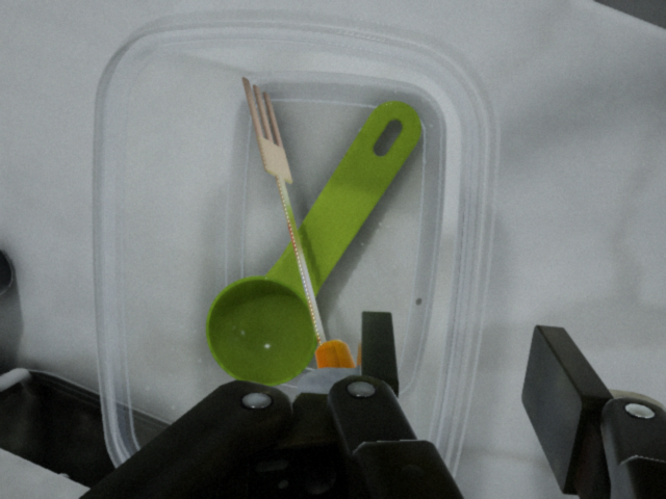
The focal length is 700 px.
the orange utensil at (328,349) vs point (583,409), which is further away
Use a full sentence.

Ranking the orange utensil at (328,349) and point (583,409) by depth, the farther comes out as the orange utensil at (328,349).

point (375,497) vs point (644,246), which is further away
Use a full sentence.

Ranking point (375,497) and point (644,246) by depth, the farther comes out as point (644,246).

point (296,446) vs point (62,22), which is further away
Use a full sentence.

Ranking point (296,446) and point (62,22) by depth, the farther comes out as point (62,22).

point (536,429) vs point (604,440), which is further away
Use a full sentence.

Ranking point (536,429) and point (604,440) by depth, the farther comes out as point (536,429).

Between the orange utensil at (328,349) and point (296,446), what's the distance (inches)? No need to be exact. Use a full sentence.

The distance of the orange utensil at (328,349) from point (296,446) is about 4 inches.

